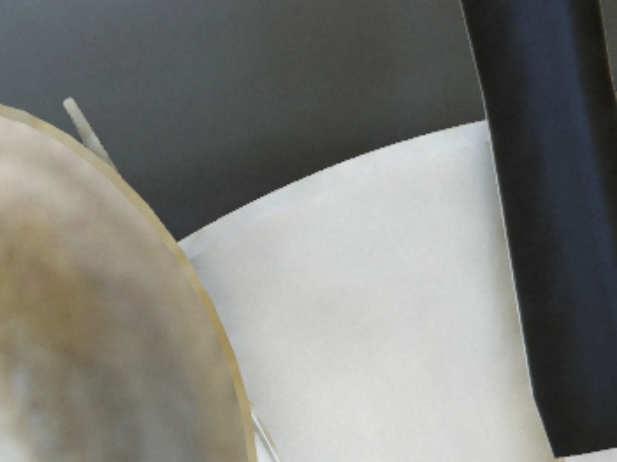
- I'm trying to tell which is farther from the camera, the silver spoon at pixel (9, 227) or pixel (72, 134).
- Looks like pixel (72, 134).
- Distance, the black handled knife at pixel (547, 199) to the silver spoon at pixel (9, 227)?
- Somewhere around 2.3 in.
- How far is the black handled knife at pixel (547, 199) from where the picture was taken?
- Approximately 22.9 in.
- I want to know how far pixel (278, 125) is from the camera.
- Approximately 29.7 in.
